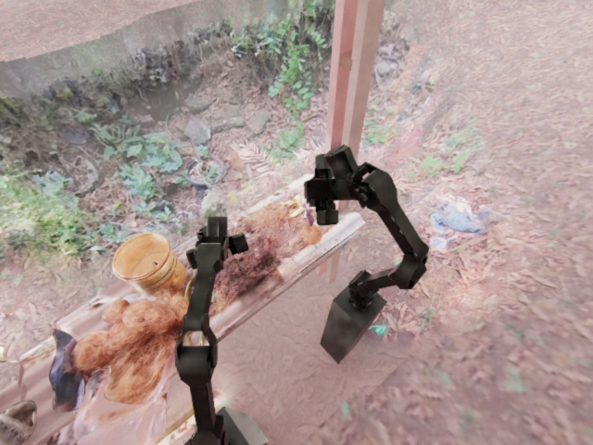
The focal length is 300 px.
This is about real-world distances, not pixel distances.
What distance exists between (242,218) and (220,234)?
0.437m

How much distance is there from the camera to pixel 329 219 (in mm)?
791

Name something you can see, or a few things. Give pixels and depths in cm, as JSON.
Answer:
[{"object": "dark glossy scrap", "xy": [62, 375], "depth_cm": 79.8}, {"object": "crumpled plastic bag", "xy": [453, 210], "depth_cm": 205.2}]

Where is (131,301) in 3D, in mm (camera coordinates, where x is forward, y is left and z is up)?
(1011, 559, -268)

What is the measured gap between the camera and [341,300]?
1082 mm

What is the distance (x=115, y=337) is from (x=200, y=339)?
24.5 centimetres

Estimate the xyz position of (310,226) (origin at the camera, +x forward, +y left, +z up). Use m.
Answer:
(1.138, -0.055, -0.016)

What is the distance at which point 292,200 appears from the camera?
1.325 meters

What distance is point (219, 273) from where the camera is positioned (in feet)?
3.621

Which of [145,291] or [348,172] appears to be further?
[145,291]

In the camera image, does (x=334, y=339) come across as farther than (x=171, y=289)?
Yes

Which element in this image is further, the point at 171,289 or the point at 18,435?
the point at 171,289

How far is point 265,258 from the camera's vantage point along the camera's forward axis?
1.134 meters

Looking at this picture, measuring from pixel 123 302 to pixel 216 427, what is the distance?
0.480m

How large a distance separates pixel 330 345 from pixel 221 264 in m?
0.940

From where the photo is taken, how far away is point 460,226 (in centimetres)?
195.8

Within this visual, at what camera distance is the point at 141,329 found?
2.849 feet

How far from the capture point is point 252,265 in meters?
1.104
